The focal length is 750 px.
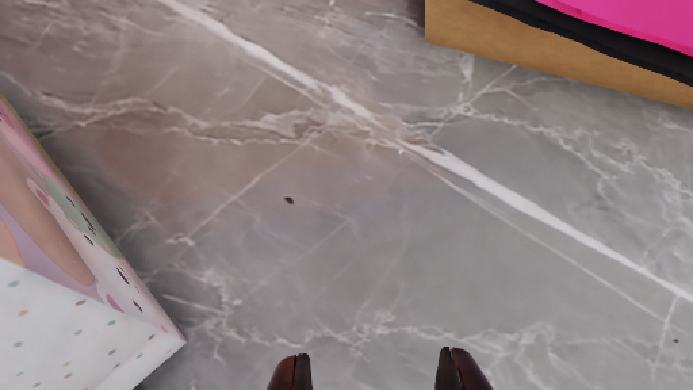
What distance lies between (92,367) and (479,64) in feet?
0.55

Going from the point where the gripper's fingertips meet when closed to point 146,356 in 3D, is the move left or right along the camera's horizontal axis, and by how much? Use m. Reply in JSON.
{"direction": "left", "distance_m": 0.066}

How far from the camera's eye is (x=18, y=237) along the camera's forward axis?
152 millimetres

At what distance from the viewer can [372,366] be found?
241 millimetres

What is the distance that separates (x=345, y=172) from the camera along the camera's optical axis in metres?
0.26

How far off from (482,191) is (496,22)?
0.06m

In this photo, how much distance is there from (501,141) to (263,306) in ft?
0.33

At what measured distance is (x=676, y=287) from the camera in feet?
0.79

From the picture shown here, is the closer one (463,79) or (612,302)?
(612,302)

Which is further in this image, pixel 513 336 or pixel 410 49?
pixel 410 49

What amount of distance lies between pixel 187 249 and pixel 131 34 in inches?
3.65

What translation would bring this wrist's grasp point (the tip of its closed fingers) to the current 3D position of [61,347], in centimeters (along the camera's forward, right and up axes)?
(7.9, -7.4, -1.0)

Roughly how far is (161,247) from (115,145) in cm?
4.5

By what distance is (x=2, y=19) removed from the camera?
0.30 meters

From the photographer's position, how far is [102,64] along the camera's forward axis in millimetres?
289

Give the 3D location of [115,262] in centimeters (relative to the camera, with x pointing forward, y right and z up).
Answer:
(23.7, -7.3, -2.1)

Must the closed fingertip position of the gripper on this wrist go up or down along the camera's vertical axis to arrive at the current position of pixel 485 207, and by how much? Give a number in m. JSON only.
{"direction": "up", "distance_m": 0.023}

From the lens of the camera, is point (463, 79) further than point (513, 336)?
Yes

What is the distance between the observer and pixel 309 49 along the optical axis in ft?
0.93

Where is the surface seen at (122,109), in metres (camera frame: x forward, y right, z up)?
(0.281, -0.084, 0.032)

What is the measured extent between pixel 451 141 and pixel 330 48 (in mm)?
59

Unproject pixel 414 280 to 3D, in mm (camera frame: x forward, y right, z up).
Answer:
(249, 23, -29)

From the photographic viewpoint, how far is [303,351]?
0.24 metres

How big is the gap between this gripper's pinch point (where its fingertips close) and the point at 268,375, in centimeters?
14.6

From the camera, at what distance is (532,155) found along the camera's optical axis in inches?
10.21
